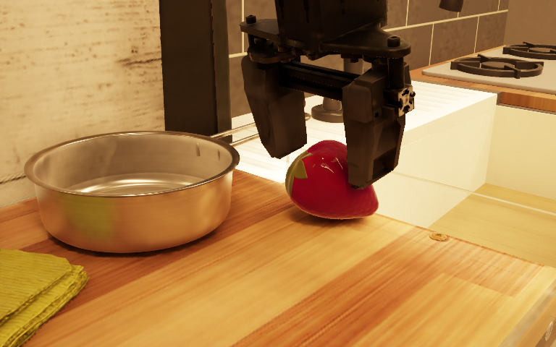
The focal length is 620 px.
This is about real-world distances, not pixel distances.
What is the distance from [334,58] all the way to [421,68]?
0.562ft

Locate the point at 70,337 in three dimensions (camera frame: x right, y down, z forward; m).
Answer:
(-0.070, 0.056, 0.210)

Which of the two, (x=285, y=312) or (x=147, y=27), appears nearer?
(x=285, y=312)

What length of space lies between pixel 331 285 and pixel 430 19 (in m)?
0.530

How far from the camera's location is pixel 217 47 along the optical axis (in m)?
0.347

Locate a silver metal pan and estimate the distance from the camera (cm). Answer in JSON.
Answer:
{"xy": [145, 168], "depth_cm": 34.1}

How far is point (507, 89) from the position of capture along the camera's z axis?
60.4 centimetres

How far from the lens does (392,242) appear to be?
0.283 metres

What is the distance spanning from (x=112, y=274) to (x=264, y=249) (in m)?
0.066

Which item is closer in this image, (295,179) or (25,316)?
(25,316)

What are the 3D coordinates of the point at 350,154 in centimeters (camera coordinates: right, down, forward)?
(3.1, -0.8, 27.0)

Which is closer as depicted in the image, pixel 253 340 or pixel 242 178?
pixel 253 340

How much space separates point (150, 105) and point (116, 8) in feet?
0.200

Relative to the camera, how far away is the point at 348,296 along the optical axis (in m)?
0.238

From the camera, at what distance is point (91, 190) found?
329mm

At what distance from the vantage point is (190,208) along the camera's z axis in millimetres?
265

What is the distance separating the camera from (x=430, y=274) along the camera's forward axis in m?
0.256

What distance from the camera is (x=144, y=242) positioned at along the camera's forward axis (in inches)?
10.23
